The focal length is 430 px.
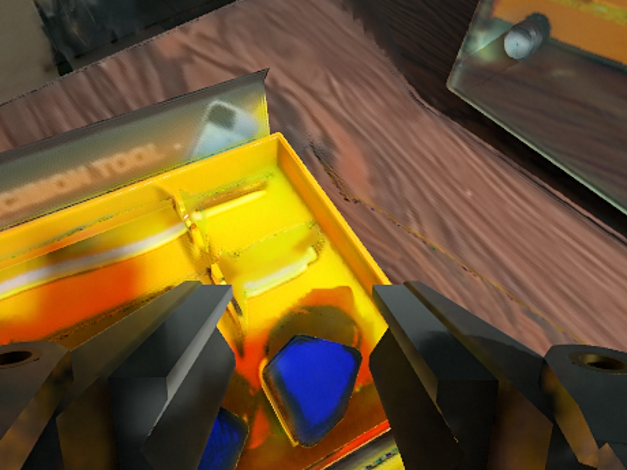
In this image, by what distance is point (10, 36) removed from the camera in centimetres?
142.2

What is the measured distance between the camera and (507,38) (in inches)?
6.40

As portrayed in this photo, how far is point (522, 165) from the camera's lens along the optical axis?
0.191 m

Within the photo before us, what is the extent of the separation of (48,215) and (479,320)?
0.410ft

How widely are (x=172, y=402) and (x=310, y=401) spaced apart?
50 millimetres

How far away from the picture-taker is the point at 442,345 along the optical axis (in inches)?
2.53

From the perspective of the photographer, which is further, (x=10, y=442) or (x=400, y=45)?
(x=400, y=45)

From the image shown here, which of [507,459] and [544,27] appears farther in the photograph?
[544,27]

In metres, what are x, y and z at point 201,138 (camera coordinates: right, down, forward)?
(-0.038, -0.028, 0.151)

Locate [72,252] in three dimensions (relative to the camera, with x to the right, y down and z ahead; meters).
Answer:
(-0.080, 0.009, 0.140)

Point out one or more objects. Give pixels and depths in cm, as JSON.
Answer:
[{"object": "pry pick", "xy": [306, 390], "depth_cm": 11.0}]

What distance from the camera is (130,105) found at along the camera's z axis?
192 mm

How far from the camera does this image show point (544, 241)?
0.169 metres

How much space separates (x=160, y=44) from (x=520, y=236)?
179 millimetres

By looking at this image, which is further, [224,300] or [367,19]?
[367,19]

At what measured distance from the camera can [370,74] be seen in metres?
0.217

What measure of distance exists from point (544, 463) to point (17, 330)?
0.139 meters

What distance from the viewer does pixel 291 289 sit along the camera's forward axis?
13.9cm
